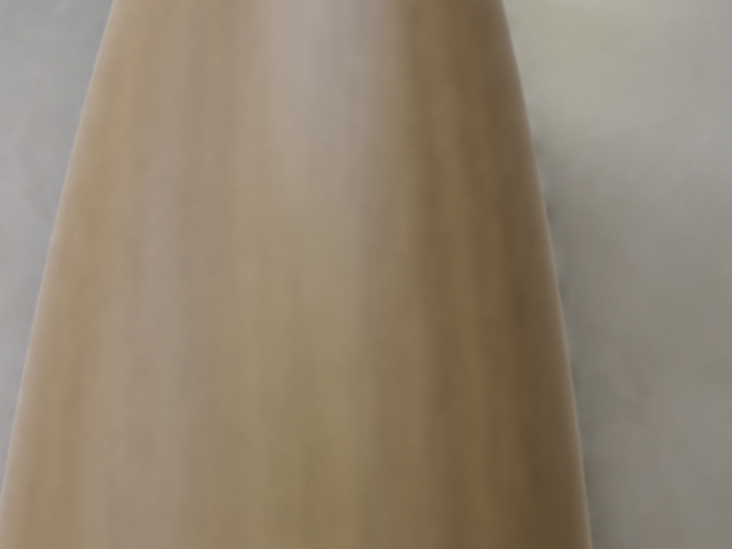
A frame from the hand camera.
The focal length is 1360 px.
The beige cup @ 253,124 appears at a camera distance of 0.148 meters.
The point at 664,70 has a depth from the camera of 0.222 meters.
From the beige cup @ 253,124 to the point at 604,80 it is 0.090 meters.
The range from the camera to the point at 586,56 is 0.222 meters.
